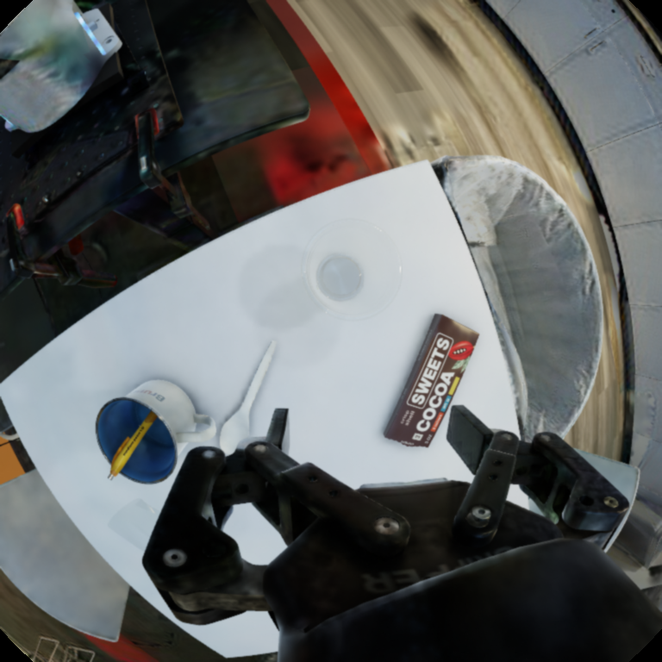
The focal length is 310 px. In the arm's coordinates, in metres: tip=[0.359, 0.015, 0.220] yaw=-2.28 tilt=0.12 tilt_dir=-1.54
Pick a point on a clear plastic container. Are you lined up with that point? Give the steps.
Clear plastic container: at (355, 282)
Spot straight below the gripper: (326, 354)
Offset right in the image ≈ 0.031 m
Offset up in the image ≈ 0.084 m
Image right, in the arm's axes = (cos(yaw), sin(yaw)) = (cos(-2.28), sin(-2.28)) = (-0.651, -0.759)
Image up, in the arm's axes = (-sin(yaw), cos(yaw)) = (0.759, -0.651)
Move = offset right · image right + offset up · image up = 0.031 · (-0.651, -0.759) + 0.084 · (0.759, -0.651) = (0.044, -0.078) m
Goal = tip + move = (0.359, 0.015) + (0.044, -0.078) = (0.403, -0.063) m
Length of the move = √(0.044² + (-0.078)²) = 0.090 m
Lined up (within 0.02 m)? 0.090 ≥ 0.02, so no
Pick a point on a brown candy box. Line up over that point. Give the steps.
Brown candy box: at (449, 351)
Spot straight below the gripper: (326, 354)
Offset right in the image ≈ 0.147 m
Offset up in the image ≈ 0.006 m
Image right, in the arm's axes = (cos(yaw), sin(yaw)) = (cos(-2.28), sin(-2.28)) = (-0.651, -0.759)
Image up, in the arm's axes = (-sin(yaw), cos(yaw)) = (0.759, -0.651)
Move = offset right · image right + offset up · image up = 0.147 · (-0.651, -0.759) + 0.006 · (0.759, -0.651) = (-0.091, -0.115) m
Goal = tip + move = (0.359, 0.015) + (-0.091, -0.115) = (0.268, -0.100) m
Length of the move = √((-0.091)² + (-0.115)²) = 0.147 m
Lined up before the move (within 0.02 m)? 0.147 ≥ 0.02, so no
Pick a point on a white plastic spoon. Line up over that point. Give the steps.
White plastic spoon: at (230, 429)
Spot straight below the gripper: (326, 354)
Offset right in the image ≈ -0.116 m
Offset up in the image ≈ -0.093 m
Image right, in the arm's axes = (cos(yaw), sin(yaw)) = (cos(-2.28), sin(-2.28)) = (-0.651, -0.759)
Image up, in the arm's axes = (-sin(yaw), cos(yaw)) = (0.759, -0.651)
Move = offset right · image right + offset up · image up = -0.116 · (-0.651, -0.759) + (-0.093) · (0.759, -0.651) = (0.005, 0.149) m
Goal = tip + move = (0.359, 0.015) + (0.005, 0.149) = (0.364, 0.164) m
Length of the move = √(0.005² + 0.149²) = 0.149 m
Lined up before the move (within 0.02 m)? 0.149 ≥ 0.02, so no
